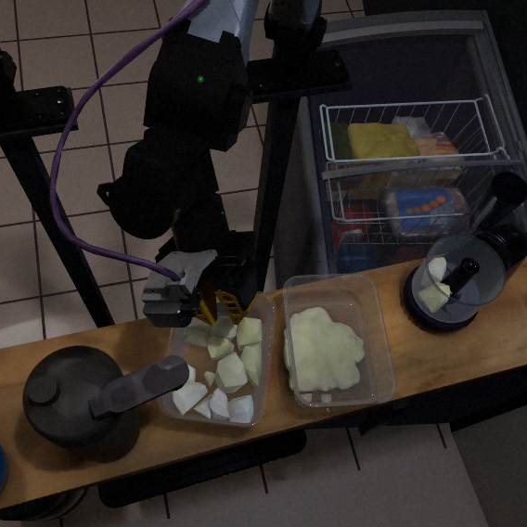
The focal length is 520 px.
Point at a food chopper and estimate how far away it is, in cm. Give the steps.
Location: (510, 244)
Opposite edges: (414, 320), (511, 224)
Size in pixels = √((511 - 414)² + (320 - 224)²) = 136 px
Physical size ≈ 17.2 cm
Depth = focal length · physical size / size in pixels = 520 · 17.2 / 136 = 65.8 cm
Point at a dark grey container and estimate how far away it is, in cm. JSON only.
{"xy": [106, 402], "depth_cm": 45.1}
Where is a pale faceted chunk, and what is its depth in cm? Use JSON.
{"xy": [230, 383], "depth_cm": 64.3}
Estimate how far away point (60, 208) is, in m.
1.035
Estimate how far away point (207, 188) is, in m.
0.495
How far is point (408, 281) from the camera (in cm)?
72.3
